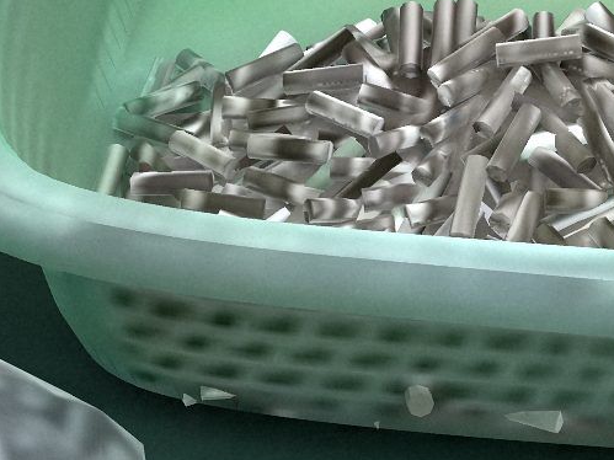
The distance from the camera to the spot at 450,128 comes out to 52.2 cm.
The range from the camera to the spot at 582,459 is 49.6 cm.
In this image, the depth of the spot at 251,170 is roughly 53.0 cm.
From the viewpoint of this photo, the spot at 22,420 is 41.5 cm away.
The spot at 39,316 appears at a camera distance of 52.1 cm.
